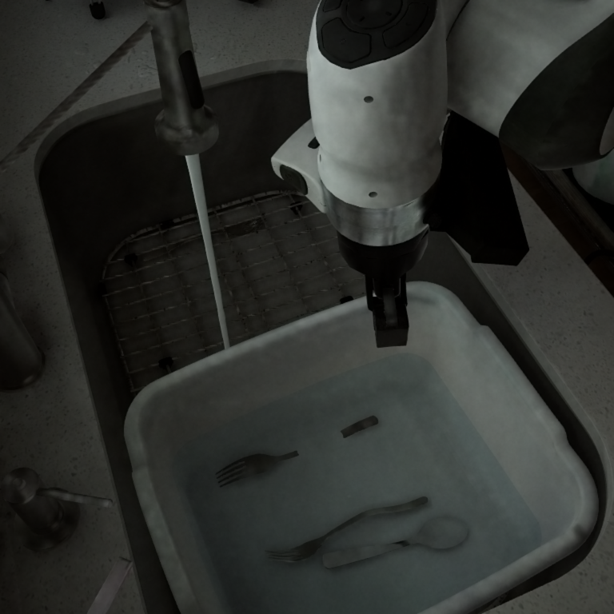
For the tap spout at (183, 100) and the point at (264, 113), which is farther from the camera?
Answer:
point at (264, 113)
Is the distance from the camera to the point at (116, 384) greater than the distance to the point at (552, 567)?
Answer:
Yep.
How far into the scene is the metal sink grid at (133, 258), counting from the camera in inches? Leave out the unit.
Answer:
41.2
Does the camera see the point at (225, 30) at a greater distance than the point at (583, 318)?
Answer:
Yep.
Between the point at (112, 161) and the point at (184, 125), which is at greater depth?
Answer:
point at (112, 161)
